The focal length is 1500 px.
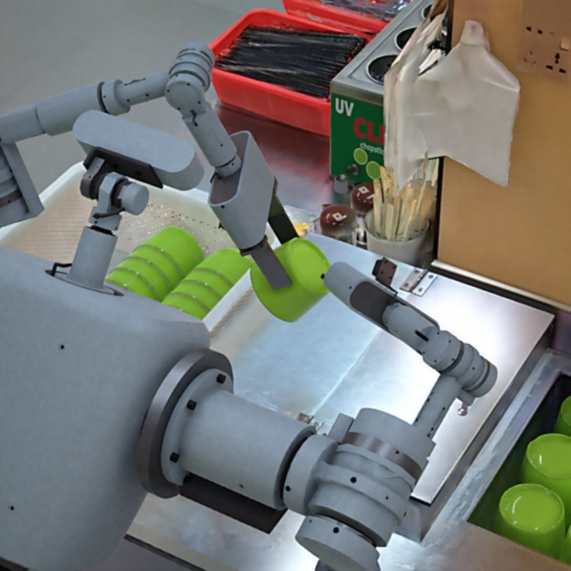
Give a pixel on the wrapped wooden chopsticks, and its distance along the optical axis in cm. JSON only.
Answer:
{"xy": [409, 224], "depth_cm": 244.4}

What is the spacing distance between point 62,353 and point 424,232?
3.588 feet

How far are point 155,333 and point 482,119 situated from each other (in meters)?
0.829

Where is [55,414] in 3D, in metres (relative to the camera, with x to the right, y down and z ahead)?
(-0.240, 0.135, 1.568)

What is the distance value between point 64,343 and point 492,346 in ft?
2.989

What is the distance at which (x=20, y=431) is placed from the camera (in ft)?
5.193

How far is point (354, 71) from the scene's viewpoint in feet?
8.808

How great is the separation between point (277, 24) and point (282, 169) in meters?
0.394

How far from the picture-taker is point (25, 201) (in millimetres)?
2157

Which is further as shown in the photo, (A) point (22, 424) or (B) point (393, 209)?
(B) point (393, 209)

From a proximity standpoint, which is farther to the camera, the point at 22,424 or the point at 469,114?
the point at 469,114

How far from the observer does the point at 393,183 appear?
7.938 ft

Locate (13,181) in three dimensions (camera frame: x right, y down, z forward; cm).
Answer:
(-38.7, -14.9, 214.0)

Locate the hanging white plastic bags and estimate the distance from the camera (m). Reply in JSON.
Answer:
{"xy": [453, 103], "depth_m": 2.220}

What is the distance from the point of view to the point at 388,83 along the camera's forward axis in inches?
89.03

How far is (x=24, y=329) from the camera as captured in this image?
1.587 metres

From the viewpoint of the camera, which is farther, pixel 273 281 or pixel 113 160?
pixel 273 281

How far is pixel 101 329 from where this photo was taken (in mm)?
1553

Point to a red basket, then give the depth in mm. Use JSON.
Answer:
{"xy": [223, 83], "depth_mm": 2949}

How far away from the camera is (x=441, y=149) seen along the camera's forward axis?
2302mm
